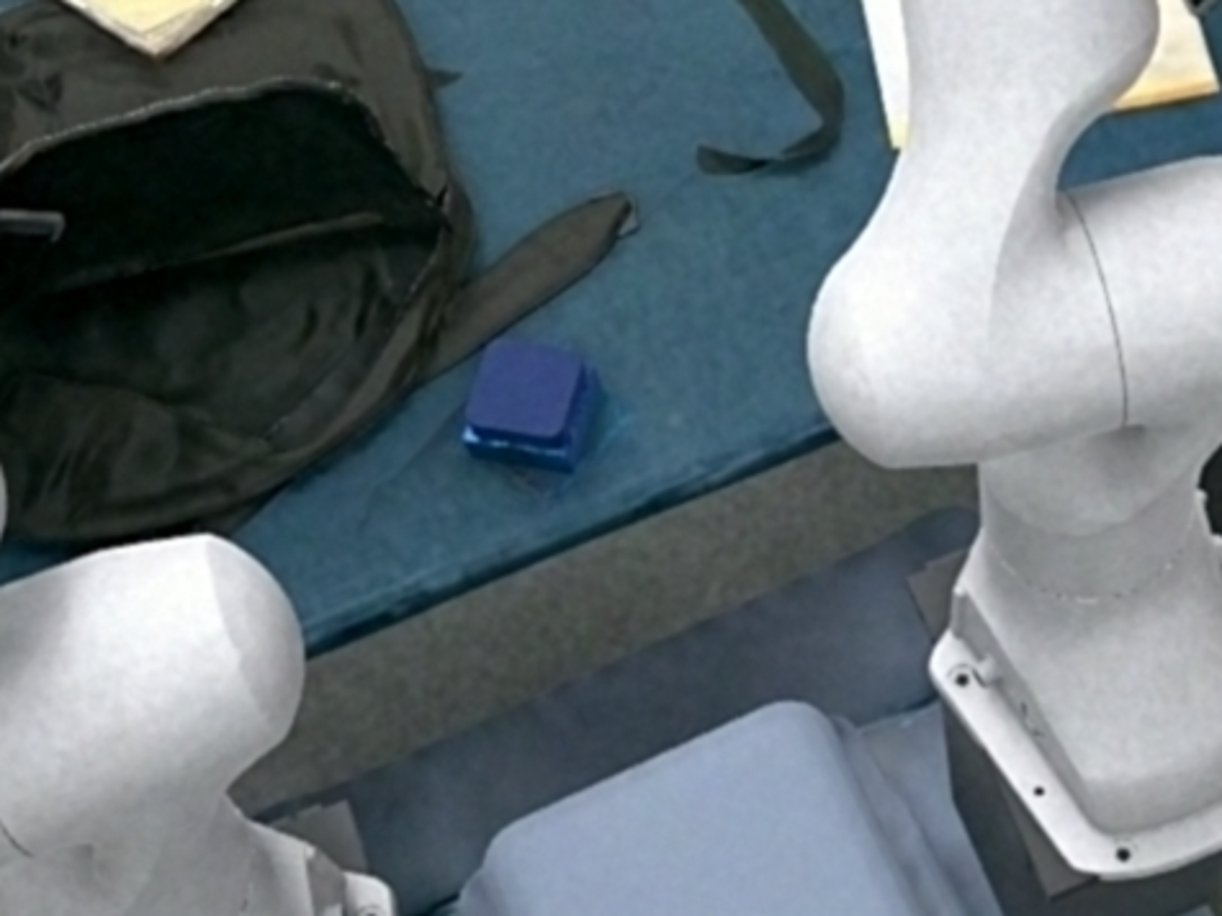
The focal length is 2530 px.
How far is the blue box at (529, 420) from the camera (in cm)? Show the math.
Real size ≈ 7.2 cm
Opposite edges: (522, 465), (542, 344)
Apparent size = √((542 - 522)² + (465 - 344)²) = 123 px
Depth = focal length × real size / apparent size = 2530 × 7.2 / 123 = 148.1 cm
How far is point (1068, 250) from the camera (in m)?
1.095
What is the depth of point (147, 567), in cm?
104.0
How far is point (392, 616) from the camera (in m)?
1.461
